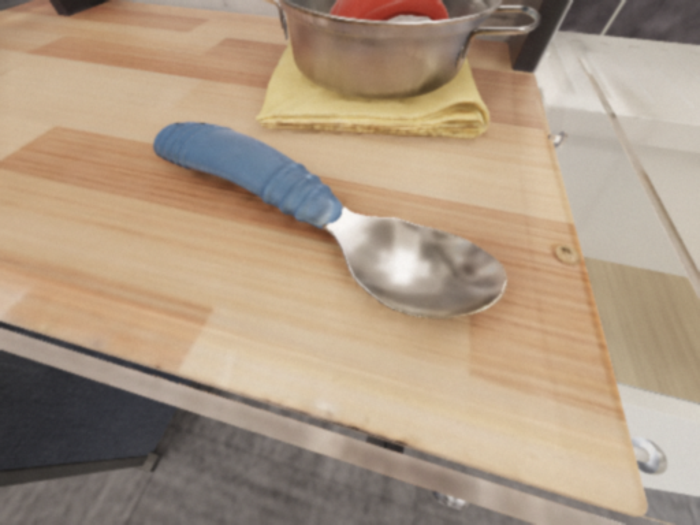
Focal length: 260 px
Tell me how far into the scene the blue handled spoon near (x=440, y=283) sits, measured from the camera.
=> About 0.074 m
How far is the yellow cloth near (x=321, y=112) to the silver metal pot near (x=343, y=56)?
=> About 0.022 m
What's the range from the camera to the silver metal pot near (x=343, y=56)?
=> About 0.104 m
